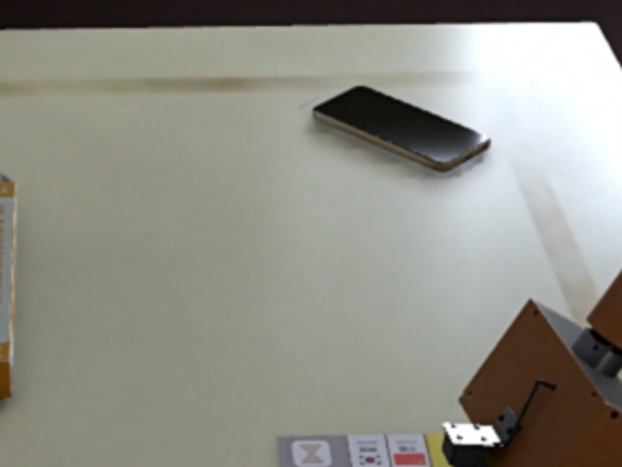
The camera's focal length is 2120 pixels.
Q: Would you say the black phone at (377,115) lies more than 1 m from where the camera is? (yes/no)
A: yes
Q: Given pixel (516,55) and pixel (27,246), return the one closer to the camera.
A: pixel (27,246)
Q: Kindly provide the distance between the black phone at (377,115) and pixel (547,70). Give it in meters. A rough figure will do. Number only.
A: 0.2
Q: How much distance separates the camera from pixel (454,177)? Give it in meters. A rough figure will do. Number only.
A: 2.0
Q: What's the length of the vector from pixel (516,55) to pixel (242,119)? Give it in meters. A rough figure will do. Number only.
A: 0.3
